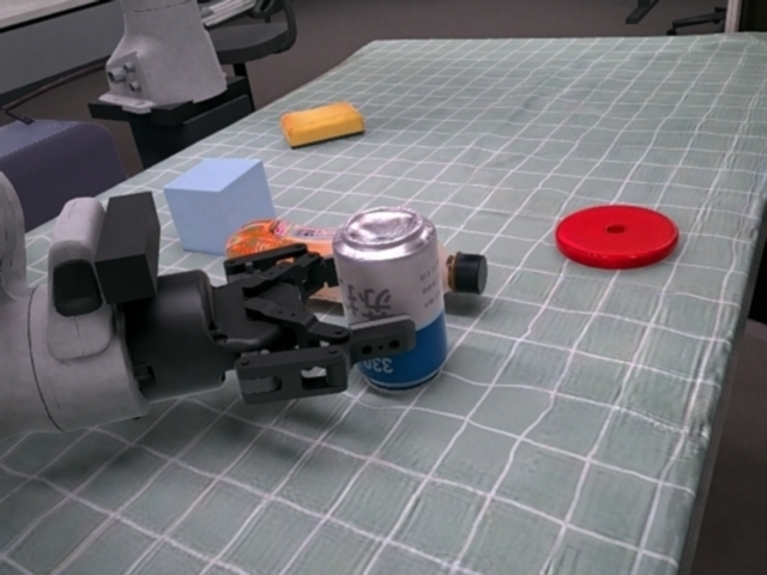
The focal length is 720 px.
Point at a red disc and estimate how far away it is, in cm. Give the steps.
Position in the image: (584, 232)
Edges: (555, 237), (678, 237)
Size in the image = 678 - 555 = 123 px
Real size: about 9.5 cm
Distance from the camera = focal length * real size / size in the image = 720 * 9.5 / 123 = 55.6 cm
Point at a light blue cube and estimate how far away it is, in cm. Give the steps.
Position in the image: (205, 219)
Edges: (173, 221), (269, 189)
Size in the image = sqrt((269 - 173)^2 + (221 - 189)^2) = 101 px
Real size: about 9.5 cm
Distance from the camera = focal length * real size / size in the image = 720 * 9.5 / 101 = 67.7 cm
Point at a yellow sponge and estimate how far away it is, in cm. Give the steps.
Position in the image: (316, 121)
Edges: (284, 133), (362, 116)
Size in the image = sqrt((362 - 284)^2 + (133 - 116)^2) = 80 px
Real size: about 10.2 cm
Distance from the camera = focal length * real size / size in the image = 720 * 10.2 / 80 = 91.8 cm
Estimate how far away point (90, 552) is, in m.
0.395
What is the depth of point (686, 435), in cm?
41.1
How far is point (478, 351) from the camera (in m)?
0.502
